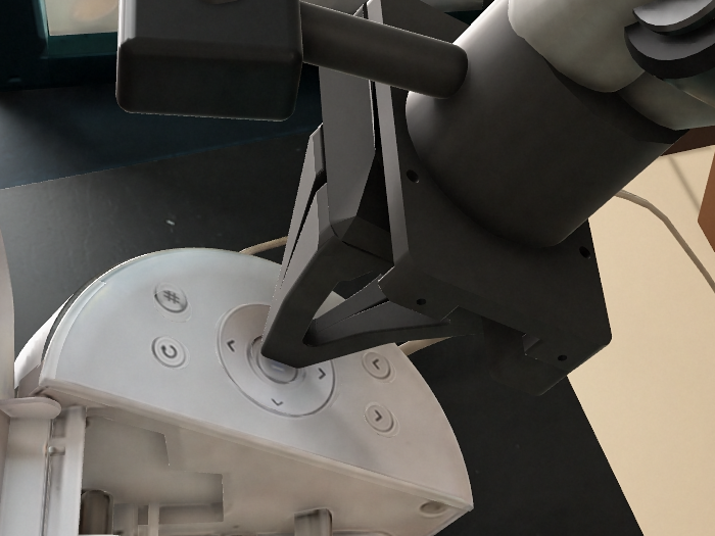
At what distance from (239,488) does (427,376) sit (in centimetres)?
12.2

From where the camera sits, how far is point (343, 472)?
500 mm

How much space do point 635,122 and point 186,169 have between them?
298 millimetres

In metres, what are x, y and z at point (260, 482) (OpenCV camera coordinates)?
(-0.029, 0.064, 0.502)

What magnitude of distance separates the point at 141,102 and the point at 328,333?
125 millimetres

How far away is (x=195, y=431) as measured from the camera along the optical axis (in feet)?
1.573

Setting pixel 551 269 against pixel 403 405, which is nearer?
pixel 551 269

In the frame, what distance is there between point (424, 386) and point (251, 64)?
0.589 feet

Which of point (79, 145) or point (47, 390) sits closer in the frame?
point (47, 390)

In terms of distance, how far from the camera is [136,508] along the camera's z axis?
52.0 cm

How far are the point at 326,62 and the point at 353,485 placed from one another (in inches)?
6.06

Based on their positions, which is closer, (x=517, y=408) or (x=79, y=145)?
(x=517, y=408)

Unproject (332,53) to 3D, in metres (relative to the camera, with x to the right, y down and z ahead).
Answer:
(-0.006, -0.051, 0.401)

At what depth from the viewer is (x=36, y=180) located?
0.667 m

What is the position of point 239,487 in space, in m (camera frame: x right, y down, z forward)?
(-0.035, 0.066, 0.504)

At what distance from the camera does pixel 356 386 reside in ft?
1.696

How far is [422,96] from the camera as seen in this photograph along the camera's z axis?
0.426 m

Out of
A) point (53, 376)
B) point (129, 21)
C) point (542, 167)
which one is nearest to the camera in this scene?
point (129, 21)

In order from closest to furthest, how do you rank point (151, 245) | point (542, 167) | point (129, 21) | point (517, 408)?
1. point (129, 21)
2. point (542, 167)
3. point (517, 408)
4. point (151, 245)

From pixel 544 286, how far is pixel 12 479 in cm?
15.1

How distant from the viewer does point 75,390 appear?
46.2cm

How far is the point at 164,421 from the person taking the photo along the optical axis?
1.558 feet

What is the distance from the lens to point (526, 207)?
416 mm
